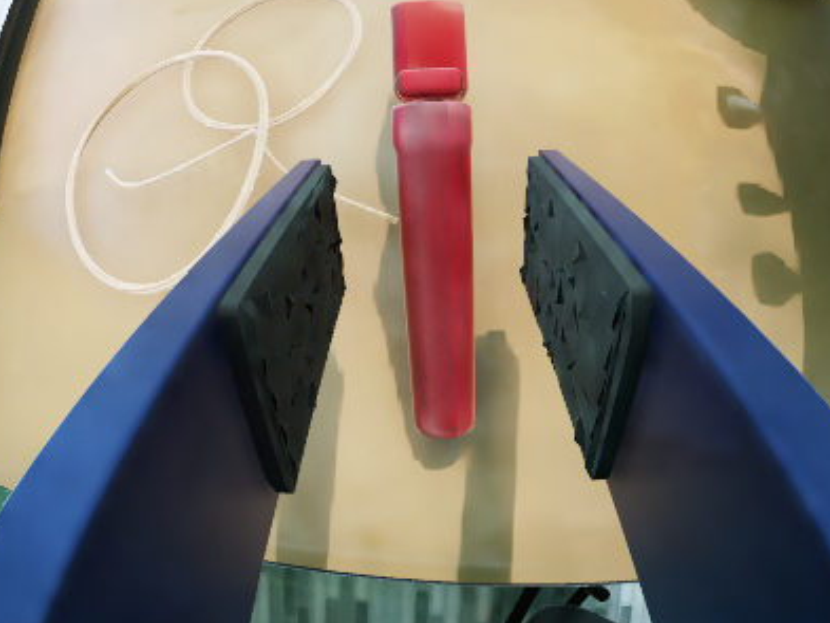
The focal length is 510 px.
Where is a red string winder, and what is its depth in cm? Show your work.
Position in the image: (448, 402)
Opposite edges: (399, 219), (472, 219)
Size in pixels = 472 - 399 = 73 px
Actual size ≈ 1.3 cm
Distance = focal length * actual size / size in pixels = 510 * 1.3 / 73 = 9.1 cm
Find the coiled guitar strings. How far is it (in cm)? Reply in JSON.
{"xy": [260, 131], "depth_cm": 12.6}
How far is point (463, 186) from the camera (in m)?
0.090
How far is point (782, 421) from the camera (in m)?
0.026
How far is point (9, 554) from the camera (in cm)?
1.8
